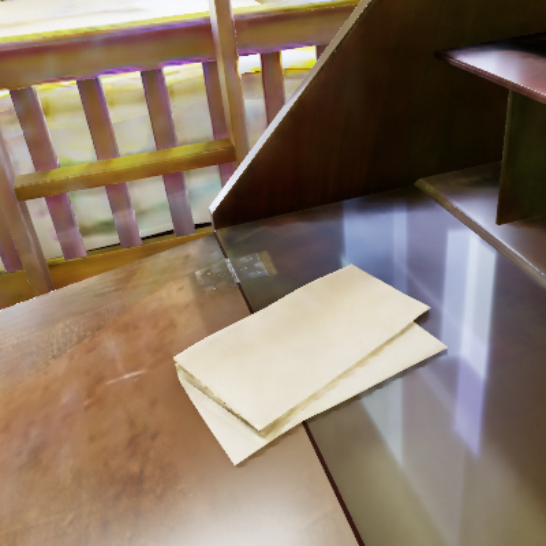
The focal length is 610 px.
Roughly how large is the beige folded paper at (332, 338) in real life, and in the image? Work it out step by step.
Physical size ≈ 18.1 cm
Endpoints: (199, 413), (409, 296)
Size in the image = √((409 − 199)² + (413 − 296)²) = 240 px
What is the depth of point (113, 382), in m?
0.449
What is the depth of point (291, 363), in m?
0.414
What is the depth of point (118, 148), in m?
1.047
